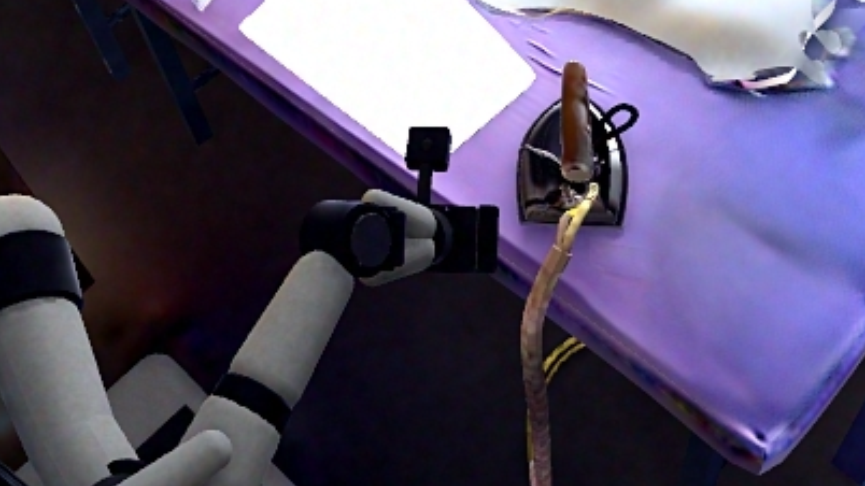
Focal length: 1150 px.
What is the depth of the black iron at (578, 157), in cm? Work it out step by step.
Real size ≈ 14.2 cm
Endpoints: (518, 150), (627, 164)
Apparent size = √((627 - 518)² + (164 - 150)²) = 110 px
Distance from the camera = focal length · real size / apparent size = 1150 · 14.2 / 110 = 148.5 cm
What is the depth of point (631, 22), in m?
1.610
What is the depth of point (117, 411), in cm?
192.7
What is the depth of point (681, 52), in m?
1.584
